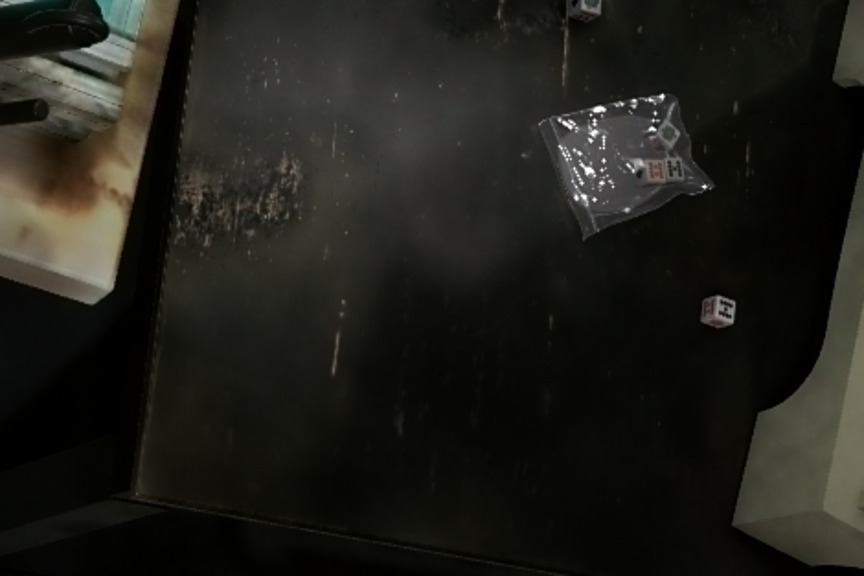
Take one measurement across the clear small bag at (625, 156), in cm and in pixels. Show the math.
Real size ~ 7.4 cm
Edges: (605, 105), (647, 211)
Apparent size = sqrt((647 - 605)**2 + (211 - 105)**2) = 114 px
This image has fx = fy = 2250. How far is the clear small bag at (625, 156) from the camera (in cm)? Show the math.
Distance from the camera = focal length * real size / apparent size = 2250 * 7.4 / 114 = 146.1 cm
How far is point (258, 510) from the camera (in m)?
1.253
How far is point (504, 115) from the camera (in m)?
1.434
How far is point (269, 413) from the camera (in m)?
1.276
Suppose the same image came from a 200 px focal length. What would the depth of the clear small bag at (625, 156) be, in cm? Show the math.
Distance from the camera = focal length * real size / apparent size = 200 * 7.4 / 114 = 13.0 cm
